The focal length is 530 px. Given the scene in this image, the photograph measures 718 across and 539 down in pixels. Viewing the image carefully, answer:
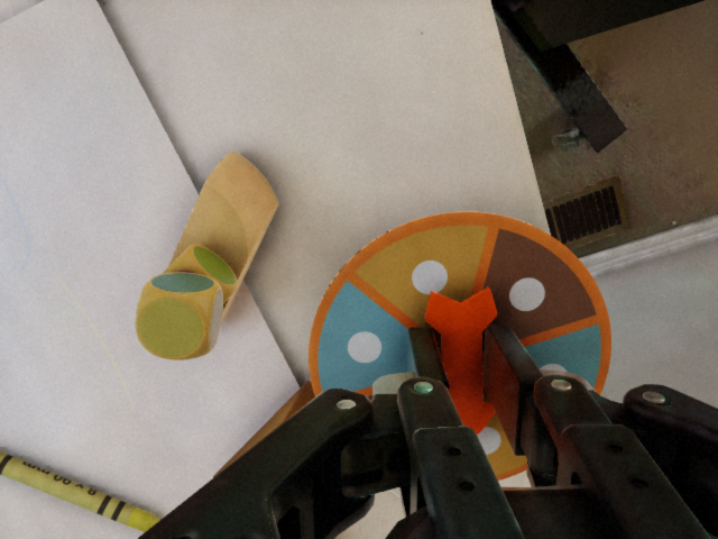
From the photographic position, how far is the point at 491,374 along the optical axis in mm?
159

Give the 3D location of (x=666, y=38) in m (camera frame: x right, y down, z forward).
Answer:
(0.682, -0.510, 1.171)

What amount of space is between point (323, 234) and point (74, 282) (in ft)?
0.324

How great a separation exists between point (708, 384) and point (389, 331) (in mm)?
846

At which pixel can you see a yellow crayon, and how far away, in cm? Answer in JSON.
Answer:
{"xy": [138, 522], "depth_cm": 23.0}

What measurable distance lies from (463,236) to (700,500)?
0.282 ft

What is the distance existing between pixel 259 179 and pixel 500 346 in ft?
0.328

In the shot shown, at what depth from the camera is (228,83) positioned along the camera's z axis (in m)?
0.186

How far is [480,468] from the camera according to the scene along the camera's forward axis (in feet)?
0.290

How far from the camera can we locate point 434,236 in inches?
6.28

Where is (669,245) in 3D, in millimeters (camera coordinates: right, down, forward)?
(748, -58, 1276)

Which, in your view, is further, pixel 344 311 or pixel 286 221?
pixel 286 221

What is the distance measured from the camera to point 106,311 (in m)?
0.209

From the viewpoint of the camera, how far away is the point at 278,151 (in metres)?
0.192

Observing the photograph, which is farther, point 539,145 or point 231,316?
point 539,145

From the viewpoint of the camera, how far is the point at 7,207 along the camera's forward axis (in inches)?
7.75

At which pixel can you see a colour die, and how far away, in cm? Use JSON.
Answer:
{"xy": [163, 313], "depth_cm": 14.1}

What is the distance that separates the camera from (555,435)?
0.353ft

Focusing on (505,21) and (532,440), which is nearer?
(532,440)
